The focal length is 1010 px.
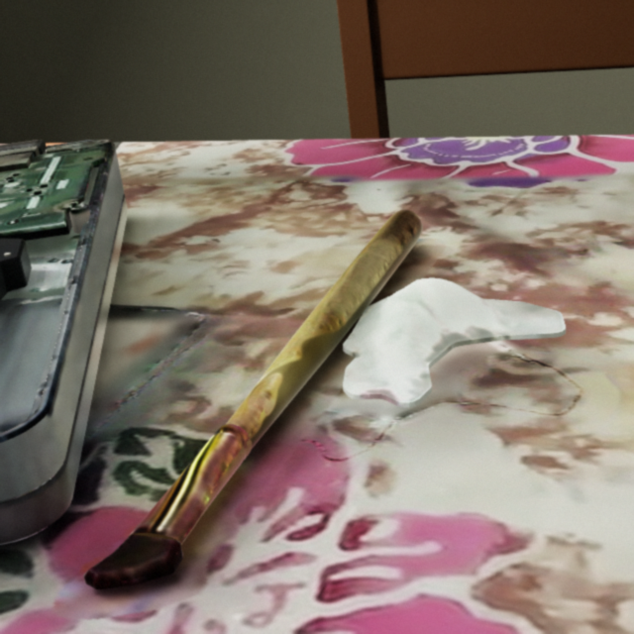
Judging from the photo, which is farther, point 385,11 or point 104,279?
point 385,11

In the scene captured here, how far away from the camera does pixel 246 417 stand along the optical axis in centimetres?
20.2

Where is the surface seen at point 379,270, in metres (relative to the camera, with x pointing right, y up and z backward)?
(0.017, 0.012, -0.268)

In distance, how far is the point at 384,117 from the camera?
3.385ft

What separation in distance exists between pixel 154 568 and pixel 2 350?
2.92 inches

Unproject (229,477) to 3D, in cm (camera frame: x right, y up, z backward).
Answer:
(-1.7, -3.1, -19.2)

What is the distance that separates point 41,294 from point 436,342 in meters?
0.096

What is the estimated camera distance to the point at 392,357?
0.760 ft

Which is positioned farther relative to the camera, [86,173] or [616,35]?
[616,35]

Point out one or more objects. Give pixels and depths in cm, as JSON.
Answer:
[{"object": "crumpled white tissue", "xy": [385, 351], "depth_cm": 23.4}, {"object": "wooden handled paintbrush", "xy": [384, 255], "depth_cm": 27.5}]

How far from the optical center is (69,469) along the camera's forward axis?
0.630 feet

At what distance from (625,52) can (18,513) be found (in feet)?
2.783

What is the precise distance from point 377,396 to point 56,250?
0.349 feet

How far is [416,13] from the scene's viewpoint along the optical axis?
0.964 meters

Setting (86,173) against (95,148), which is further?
(95,148)

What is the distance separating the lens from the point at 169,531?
173mm

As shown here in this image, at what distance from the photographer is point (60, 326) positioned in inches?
8.48

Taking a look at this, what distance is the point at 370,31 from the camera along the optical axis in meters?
0.982
